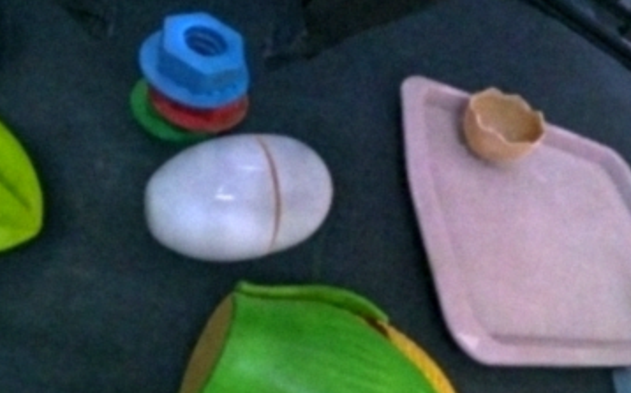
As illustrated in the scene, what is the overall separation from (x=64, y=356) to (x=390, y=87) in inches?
7.22

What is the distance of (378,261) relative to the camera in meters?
0.166

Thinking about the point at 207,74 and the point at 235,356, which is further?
the point at 207,74

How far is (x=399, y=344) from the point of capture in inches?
4.36

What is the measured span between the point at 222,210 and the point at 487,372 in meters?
0.126

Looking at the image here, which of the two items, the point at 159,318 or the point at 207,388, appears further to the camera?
the point at 159,318

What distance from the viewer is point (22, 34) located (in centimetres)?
14.6

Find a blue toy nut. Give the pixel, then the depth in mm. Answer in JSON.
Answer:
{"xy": [180, 78], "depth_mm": 124}

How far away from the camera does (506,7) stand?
368mm

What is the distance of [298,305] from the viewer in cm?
10.4

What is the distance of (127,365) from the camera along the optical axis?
119 mm

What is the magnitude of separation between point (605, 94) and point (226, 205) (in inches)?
16.96

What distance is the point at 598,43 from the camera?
0.435 m

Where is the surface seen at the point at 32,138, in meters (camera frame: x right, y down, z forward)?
(-0.086, -0.019, 0.133)

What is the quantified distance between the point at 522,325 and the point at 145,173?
16.8cm

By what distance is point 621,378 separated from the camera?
18.6 centimetres

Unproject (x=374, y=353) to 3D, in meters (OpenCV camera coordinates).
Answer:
(0.015, 0.036, 0.100)

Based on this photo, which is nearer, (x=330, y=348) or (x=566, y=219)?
(x=330, y=348)
